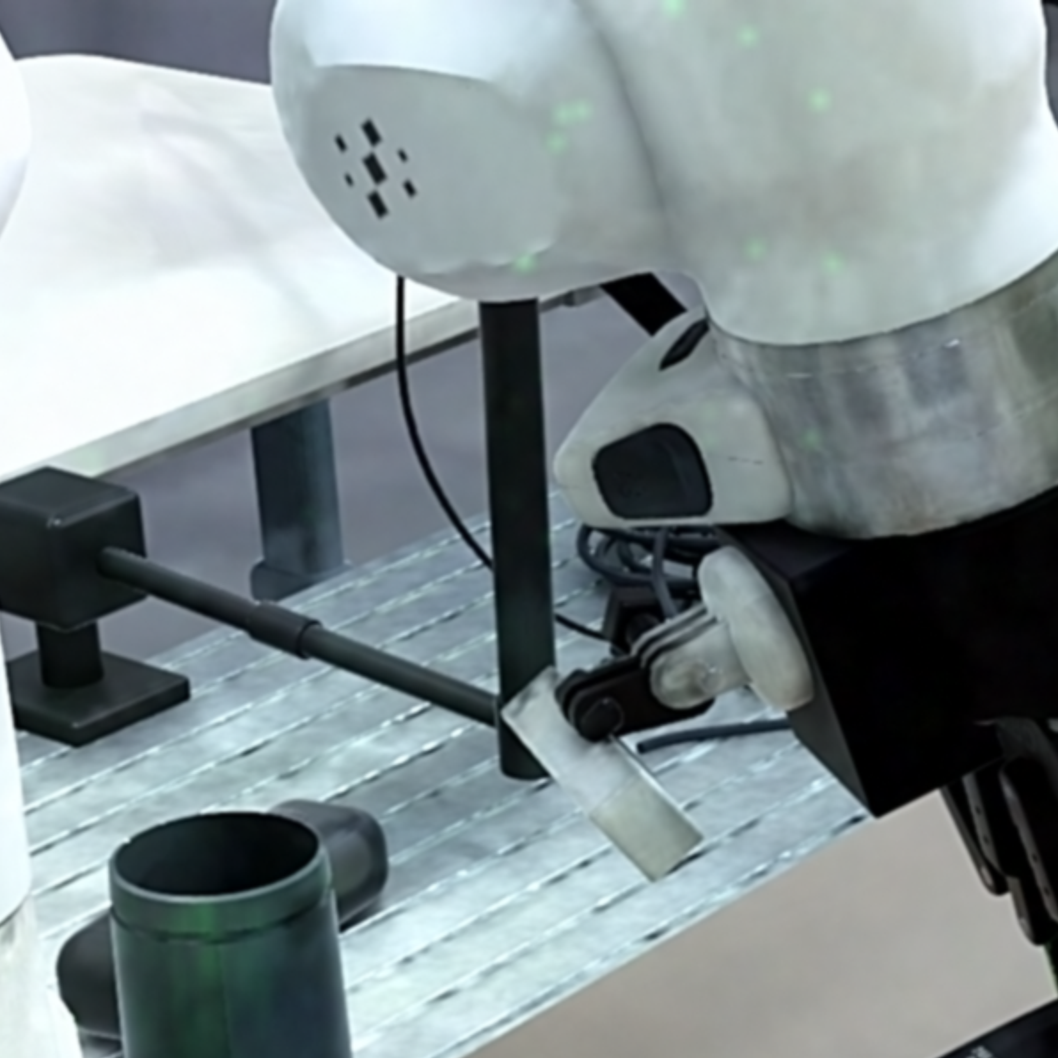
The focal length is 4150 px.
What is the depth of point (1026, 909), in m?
1.008
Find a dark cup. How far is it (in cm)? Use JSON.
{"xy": [208, 1028], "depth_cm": 131.9}
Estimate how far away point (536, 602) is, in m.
1.541
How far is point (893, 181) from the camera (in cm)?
86.1
